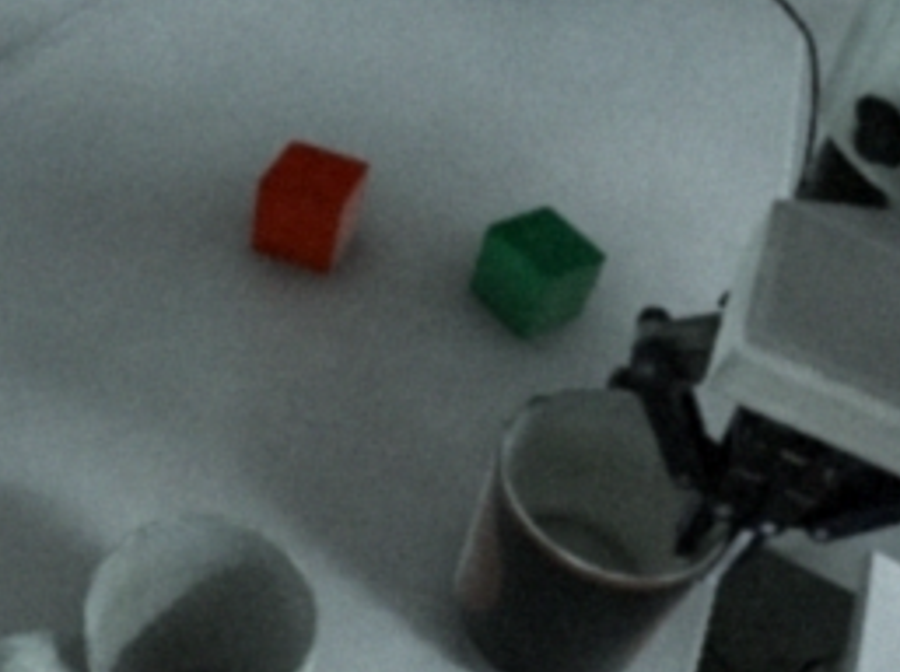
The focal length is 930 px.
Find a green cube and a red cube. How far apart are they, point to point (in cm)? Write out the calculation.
Green cube: pixel (562, 274), depth ≈ 48.1 cm
Red cube: pixel (316, 222), depth ≈ 49.3 cm
Difference in the image plane ≈ 13.4 cm
Depth difference = 49.3 - 48.1 = 1.2 cm
Distance = √(difference in the image plane² + depth difference²) = √(13.4² + 1.2²) = 13.5 cm
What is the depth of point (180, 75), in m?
0.632
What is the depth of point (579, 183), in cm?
63.1
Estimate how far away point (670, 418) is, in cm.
28.1
